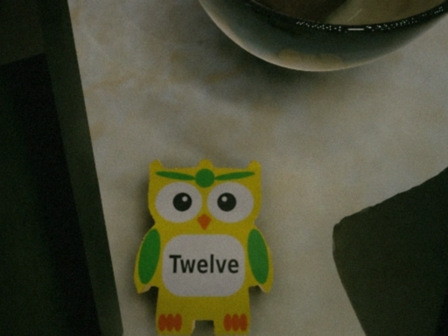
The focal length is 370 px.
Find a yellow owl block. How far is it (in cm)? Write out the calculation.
Pixel: (215, 268)
Opposite edges: (203, 159), (203, 320)
Size in the image = 320 − 159 = 161 px
Actual size ≈ 6.5 cm
Distance from the camera = focal length × actual size ÷ size in the image = 370 × 6.5 ÷ 161 = 14.9 cm
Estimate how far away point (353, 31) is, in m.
0.119
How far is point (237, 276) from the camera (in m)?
0.147
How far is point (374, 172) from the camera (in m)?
0.178
